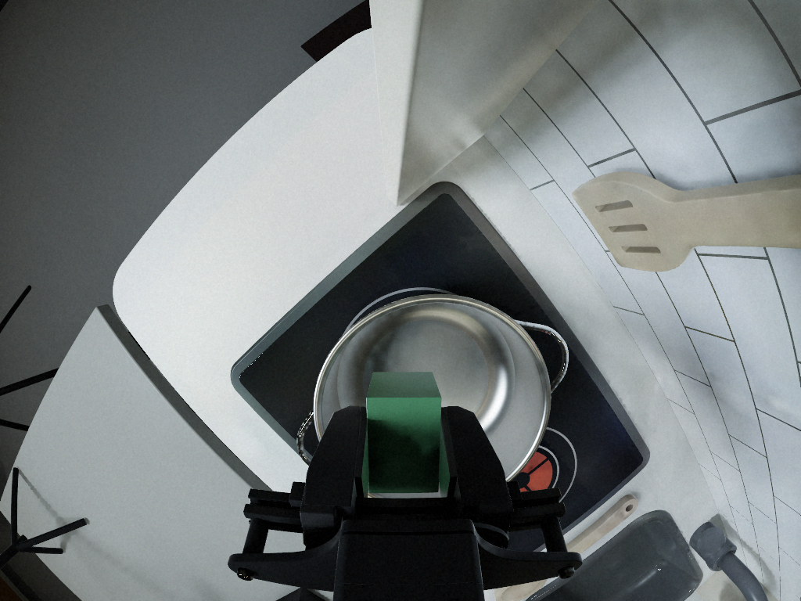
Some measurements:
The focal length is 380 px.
[request] What planar nudge makes the fingers point straight at the wooden spoon at (603, 524) in inches? Answer in JSON. Use signs: + is left and down.
[reply] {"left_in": -6.6, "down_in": 6.9}
[request] Give the depth of the wooden spoon at (603, 524) relative to the camera. [inches] Answer in JSON.
[reply] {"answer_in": 9.9}
